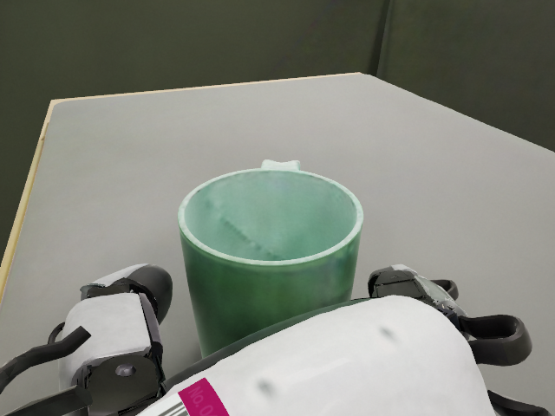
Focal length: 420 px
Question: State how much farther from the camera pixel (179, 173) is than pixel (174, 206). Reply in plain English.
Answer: The range offset of pixel (179, 173) beyond pixel (174, 206) is 61 millimeters.

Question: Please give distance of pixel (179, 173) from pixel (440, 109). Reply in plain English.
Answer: Between pixel (179, 173) and pixel (440, 109), the distance is 435 millimeters.

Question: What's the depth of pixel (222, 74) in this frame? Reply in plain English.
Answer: The z-distance from the camera to pixel (222, 74) is 985 millimeters.

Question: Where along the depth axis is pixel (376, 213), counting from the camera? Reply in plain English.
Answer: Seen from the camera, pixel (376, 213) lies at a depth of 387 millimeters.

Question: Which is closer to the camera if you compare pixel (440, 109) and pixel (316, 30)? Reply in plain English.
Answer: Depth-wise, of pixel (440, 109) and pixel (316, 30), the nearer is pixel (440, 109).

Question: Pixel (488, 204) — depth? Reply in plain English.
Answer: The distance between the lens and pixel (488, 204) is 402 millimeters.

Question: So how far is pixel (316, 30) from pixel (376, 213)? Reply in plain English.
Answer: The 3D distance between pixel (316, 30) and pixel (376, 213) comes to 765 millimeters.

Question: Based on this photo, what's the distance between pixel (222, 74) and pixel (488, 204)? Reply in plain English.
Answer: As the crow flies, pixel (222, 74) to pixel (488, 204) is 741 millimeters.

